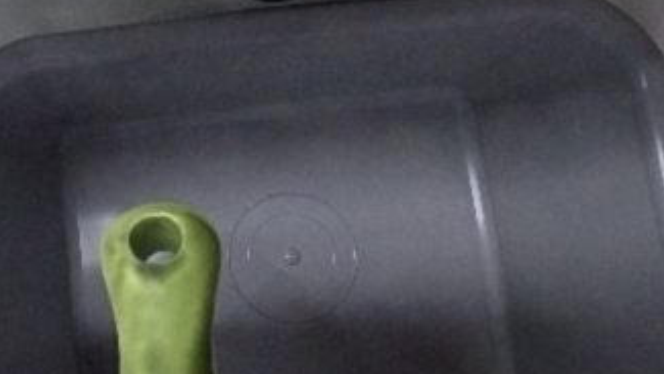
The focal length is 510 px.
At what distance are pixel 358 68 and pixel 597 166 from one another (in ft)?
0.286

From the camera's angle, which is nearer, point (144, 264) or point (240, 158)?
point (144, 264)

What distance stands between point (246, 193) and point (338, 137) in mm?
48

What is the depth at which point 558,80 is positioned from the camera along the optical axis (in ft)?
0.742

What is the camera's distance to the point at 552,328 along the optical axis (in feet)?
0.784

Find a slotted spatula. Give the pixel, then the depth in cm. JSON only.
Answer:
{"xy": [180, 311], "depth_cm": 8.2}

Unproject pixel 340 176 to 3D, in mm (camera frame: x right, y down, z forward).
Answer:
(-1, -5, 242)

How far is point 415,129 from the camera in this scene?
25.6cm

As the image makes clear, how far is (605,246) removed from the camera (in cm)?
22.0

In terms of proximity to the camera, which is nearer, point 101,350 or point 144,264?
point 144,264

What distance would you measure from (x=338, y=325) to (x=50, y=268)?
4.92 inches

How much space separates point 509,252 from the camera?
252 millimetres

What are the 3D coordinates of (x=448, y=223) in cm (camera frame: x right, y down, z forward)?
(4.3, 1.6, 25.5)

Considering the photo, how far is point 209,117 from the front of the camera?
0.738 feet

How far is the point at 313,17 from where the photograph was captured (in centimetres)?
17.4

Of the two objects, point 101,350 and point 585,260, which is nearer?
point 101,350

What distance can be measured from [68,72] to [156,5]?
3.7 centimetres

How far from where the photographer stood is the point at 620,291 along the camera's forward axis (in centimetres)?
21.8
